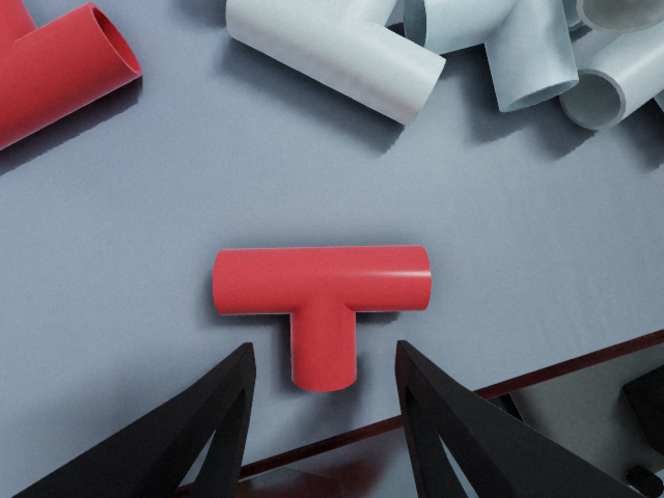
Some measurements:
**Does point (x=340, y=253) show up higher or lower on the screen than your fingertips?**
higher

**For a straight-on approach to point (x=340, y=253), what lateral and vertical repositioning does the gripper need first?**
right 0.005 m, up 0.033 m

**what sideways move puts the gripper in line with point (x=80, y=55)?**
left 0.079 m

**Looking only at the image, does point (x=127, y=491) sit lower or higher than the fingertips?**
lower

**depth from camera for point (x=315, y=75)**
roughly 0.115 m

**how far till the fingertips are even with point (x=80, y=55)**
roughly 0.033 m

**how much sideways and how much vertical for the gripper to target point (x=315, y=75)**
left 0.003 m, up 0.089 m

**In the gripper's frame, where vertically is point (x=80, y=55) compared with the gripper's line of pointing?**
up 0.094 m

